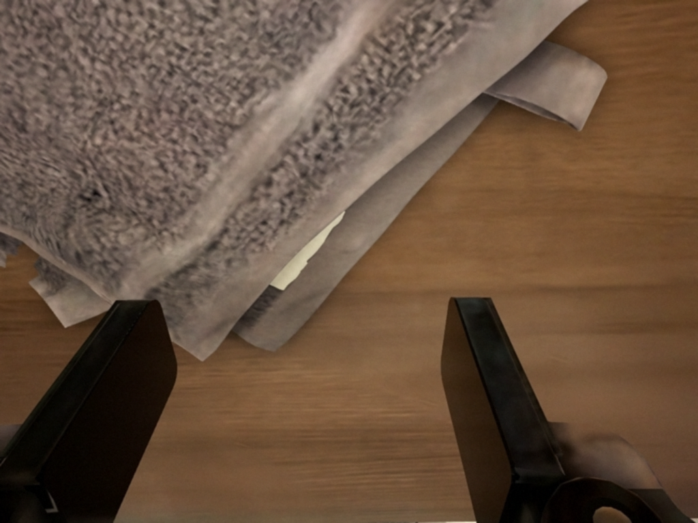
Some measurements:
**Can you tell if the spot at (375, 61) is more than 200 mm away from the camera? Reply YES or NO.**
NO

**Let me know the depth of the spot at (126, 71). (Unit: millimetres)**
110

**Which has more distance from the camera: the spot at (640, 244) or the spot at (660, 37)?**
spot at (640, 244)

